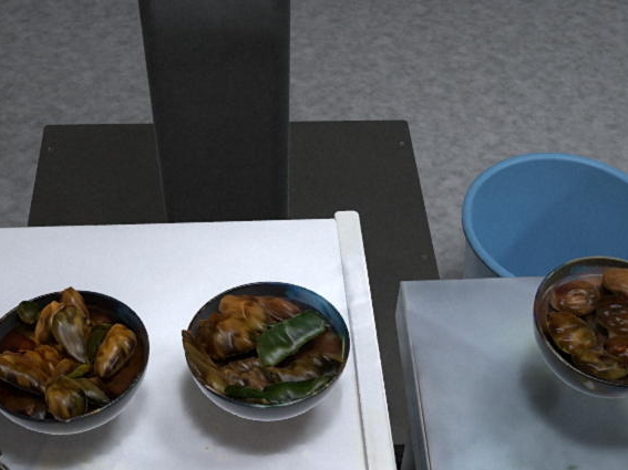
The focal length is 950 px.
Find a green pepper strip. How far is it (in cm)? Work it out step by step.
Pixel: (270, 342)
Endpoints: (258, 354), (323, 317)
Size in the image = sqrt((323 - 258)^2 + (354 - 317)^2) = 75 px
Actual size ≈ 5.1 cm
Depth = focal length * actual size / size in the image = 950 * 5.1 / 75 = 64.6 cm
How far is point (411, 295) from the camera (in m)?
0.73
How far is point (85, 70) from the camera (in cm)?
225.0
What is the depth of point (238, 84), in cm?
94.1
